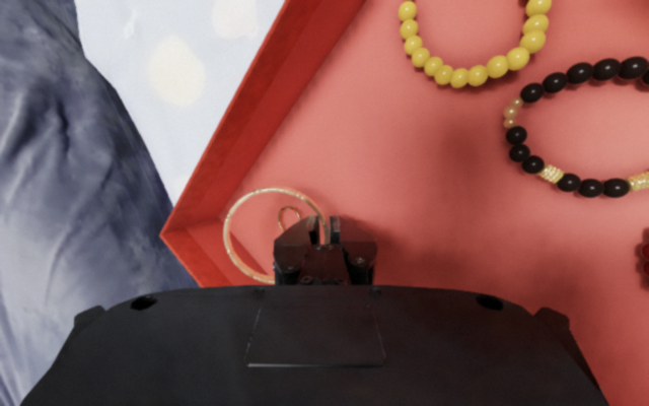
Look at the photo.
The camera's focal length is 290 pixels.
Input: Pixel (500, 92): less than 9 centimetres from camera? Write 1 for yes and 0 for no.
Output: 0
Input: Pixel (467, 240) or the black bead bracelet at (621, 187), which one's closer?
Output: the black bead bracelet at (621, 187)
Input: What distance is the yellow bead bracelet at (534, 7) from the camera at? Use cm. Roughly is fine. Don't use digits.
Output: eleven centimetres
Input: If I drew a straight line from pixel (467, 240) to the black bead bracelet at (621, 187), how long would it be? Use cm. Roughly is fine. Don't use digits.
Output: six centimetres
Input: From where this photo was taken, how far away is the thin bangle at (309, 202)? Use cm. Roughly is fine. Don't use digits.
Output: fifteen centimetres
Input: Pixel (551, 324) or pixel (372, 2), which one's closer?
Output: pixel (551, 324)
Input: Which one is farther, camera-wise: pixel (366, 88) or pixel (503, 349)?
Output: pixel (366, 88)
